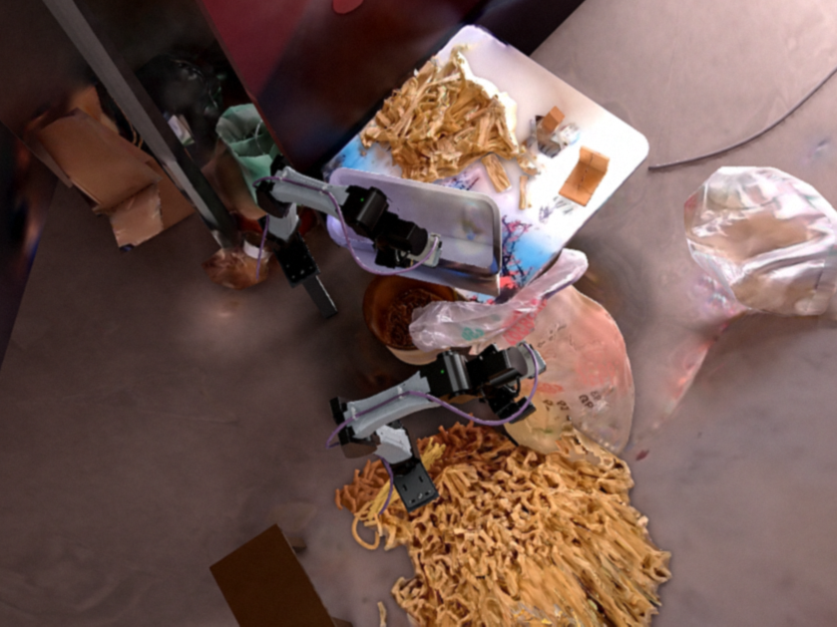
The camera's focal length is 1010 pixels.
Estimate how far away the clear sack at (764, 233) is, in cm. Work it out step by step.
Actual size: about 44.3 cm
Edge pixels: (706, 179), (832, 297)
Size in the image = sqrt((832 - 706)^2 + (297 - 179)^2) = 173 px
Depth = focal length * actual size / size in the image = 1010 * 44.3 / 173 = 258.6 cm
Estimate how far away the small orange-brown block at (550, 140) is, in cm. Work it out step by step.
Actual size: about 10.8 cm
Edge pixels: (549, 111), (552, 156)
Size in the image = sqrt((552 - 549)^2 + (156 - 111)^2) = 45 px
Depth = focal length * actual size / size in the image = 1010 * 10.8 / 45 = 242.4 cm
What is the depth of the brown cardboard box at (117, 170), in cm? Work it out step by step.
Actual size: about 21.2 cm
Edge pixels: (82, 196), (144, 151)
Size in the image = sqrt((144 - 82)^2 + (196 - 151)^2) = 77 px
Depth = focal length * actual size / size in the image = 1010 * 21.2 / 77 = 278.1 cm
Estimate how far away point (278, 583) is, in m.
2.456
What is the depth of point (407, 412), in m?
1.811
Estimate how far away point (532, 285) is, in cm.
236.0
